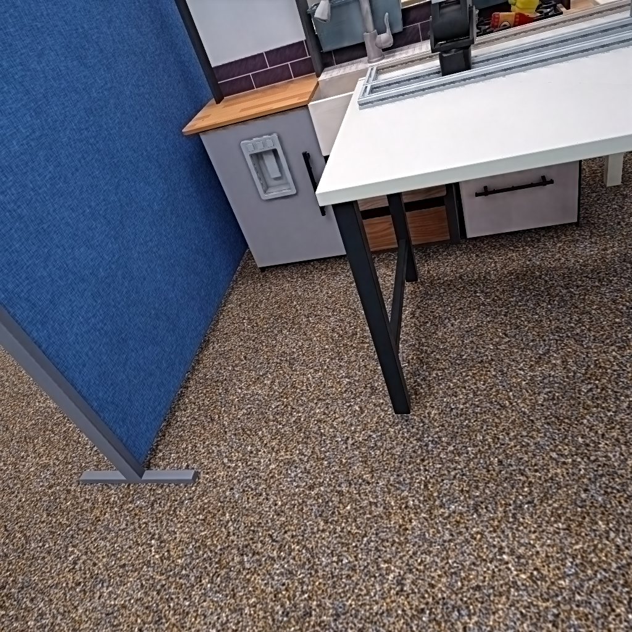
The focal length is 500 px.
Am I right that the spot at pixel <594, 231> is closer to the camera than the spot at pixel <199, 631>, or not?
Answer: Nope
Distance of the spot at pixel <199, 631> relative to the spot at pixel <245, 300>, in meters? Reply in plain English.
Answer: Straight-line distance, the spot at pixel <245, 300> to the spot at pixel <199, 631>: 0.98 m.
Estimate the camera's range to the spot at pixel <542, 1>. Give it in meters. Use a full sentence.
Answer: From the viewpoint of this photo, the spot at pixel <542, 1> is 1.32 m away.
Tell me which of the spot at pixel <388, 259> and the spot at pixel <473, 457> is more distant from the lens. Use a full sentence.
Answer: As for the spot at pixel <388, 259> and the spot at pixel <473, 457>, the farther away is the spot at pixel <388, 259>.
